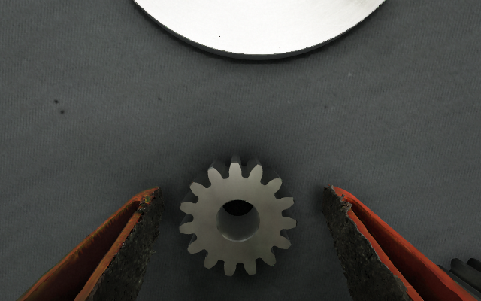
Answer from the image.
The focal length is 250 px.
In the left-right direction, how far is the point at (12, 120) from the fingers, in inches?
4.0 in left
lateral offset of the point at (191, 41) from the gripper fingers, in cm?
2.1 cm left
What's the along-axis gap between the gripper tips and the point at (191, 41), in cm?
about 3.0 cm
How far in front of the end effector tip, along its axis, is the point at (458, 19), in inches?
about 1.6 in
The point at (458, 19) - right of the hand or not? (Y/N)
Y
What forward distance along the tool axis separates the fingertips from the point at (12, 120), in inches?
about 0.9 in
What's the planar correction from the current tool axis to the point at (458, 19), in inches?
3.6 in right, then 2.7 in up
